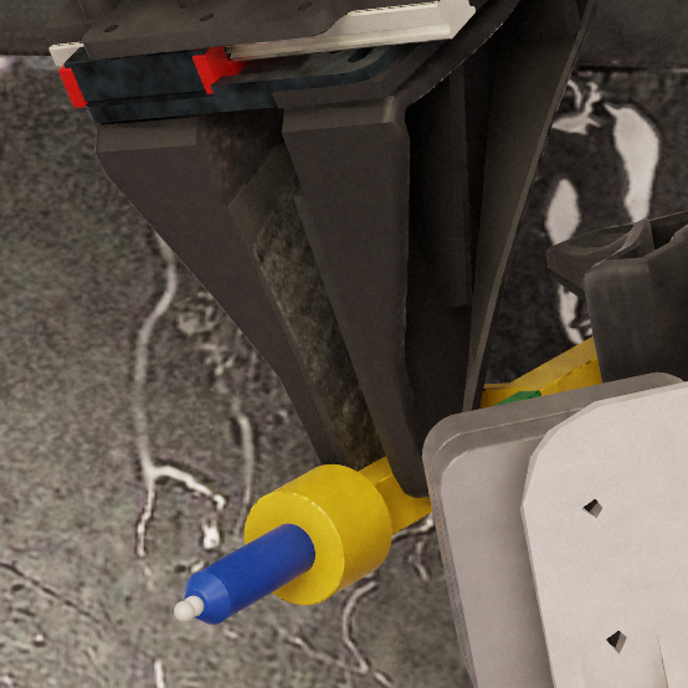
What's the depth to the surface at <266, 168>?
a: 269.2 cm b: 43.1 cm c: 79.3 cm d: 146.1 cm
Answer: c
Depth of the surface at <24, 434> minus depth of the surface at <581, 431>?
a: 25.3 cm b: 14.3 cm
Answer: a
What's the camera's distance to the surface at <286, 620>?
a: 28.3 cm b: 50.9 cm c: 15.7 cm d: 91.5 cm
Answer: d
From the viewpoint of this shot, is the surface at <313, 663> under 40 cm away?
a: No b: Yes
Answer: a
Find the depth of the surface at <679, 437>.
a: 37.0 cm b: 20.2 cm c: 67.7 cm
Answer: c
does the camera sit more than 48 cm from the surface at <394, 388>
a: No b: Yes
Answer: b
